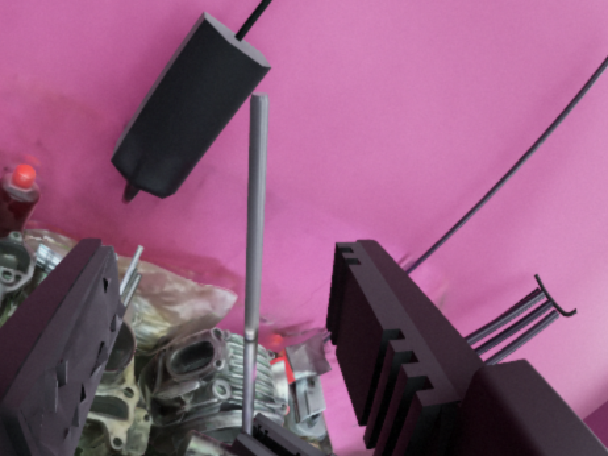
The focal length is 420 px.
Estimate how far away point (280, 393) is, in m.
0.356
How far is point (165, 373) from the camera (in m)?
0.355
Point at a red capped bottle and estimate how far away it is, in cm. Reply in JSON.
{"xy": [1, 220], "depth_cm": 32.5}
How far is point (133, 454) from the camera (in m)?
0.284
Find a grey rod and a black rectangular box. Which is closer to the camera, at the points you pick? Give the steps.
Grey rod: pixel (259, 100), depth ≈ 9.6 cm
Black rectangular box: pixel (211, 67), depth ≈ 26.4 cm
Compare the depths: 9.6 < 26.4
Answer: grey rod
